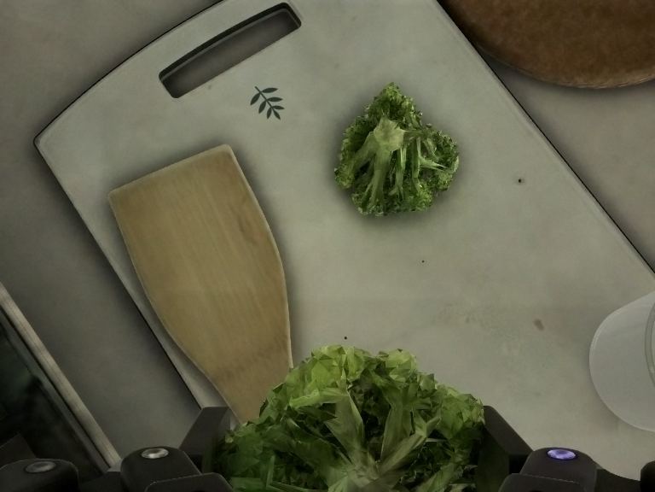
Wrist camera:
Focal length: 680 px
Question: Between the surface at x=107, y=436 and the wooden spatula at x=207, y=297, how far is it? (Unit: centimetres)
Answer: ~7.7 centimetres

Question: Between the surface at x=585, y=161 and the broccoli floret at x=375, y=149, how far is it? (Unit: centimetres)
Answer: ~12.0 centimetres

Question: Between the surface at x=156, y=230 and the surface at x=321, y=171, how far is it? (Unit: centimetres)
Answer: ~8.4 centimetres

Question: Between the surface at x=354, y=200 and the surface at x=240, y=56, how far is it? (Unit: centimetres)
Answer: ~10.2 centimetres

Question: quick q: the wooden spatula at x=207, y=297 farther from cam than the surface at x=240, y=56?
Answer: no

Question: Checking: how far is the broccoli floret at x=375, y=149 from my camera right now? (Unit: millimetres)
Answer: ~309 millimetres

